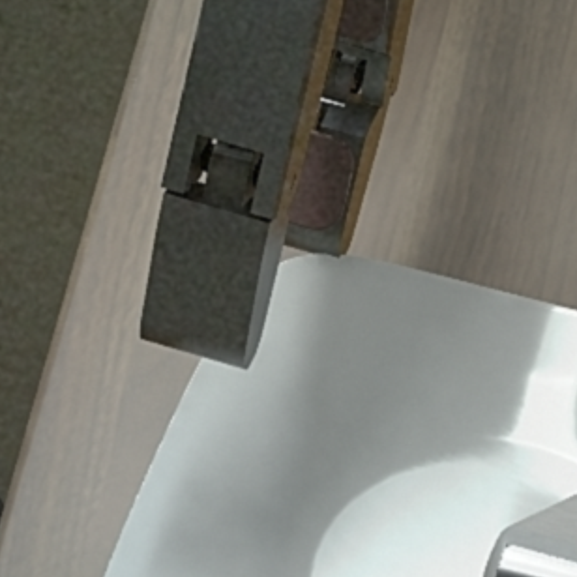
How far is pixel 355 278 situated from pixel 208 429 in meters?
0.073

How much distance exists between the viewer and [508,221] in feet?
4.975

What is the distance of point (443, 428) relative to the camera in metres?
1.363

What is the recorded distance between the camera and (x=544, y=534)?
97.6cm

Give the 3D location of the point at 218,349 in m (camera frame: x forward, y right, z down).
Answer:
(1.271, -0.021, 0.018)

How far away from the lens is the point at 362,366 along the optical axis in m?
1.371

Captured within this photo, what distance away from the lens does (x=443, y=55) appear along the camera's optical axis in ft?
5.116

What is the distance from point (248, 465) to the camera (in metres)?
1.349

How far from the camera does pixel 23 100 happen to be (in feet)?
8.684

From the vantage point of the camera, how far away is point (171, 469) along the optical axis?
4.404 feet

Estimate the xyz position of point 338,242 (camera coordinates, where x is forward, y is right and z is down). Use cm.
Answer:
(137.9, 1.6, -1.5)

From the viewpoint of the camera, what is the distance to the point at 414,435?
1.361 metres

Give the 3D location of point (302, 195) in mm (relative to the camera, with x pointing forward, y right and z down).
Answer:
(1376, 5, -30)
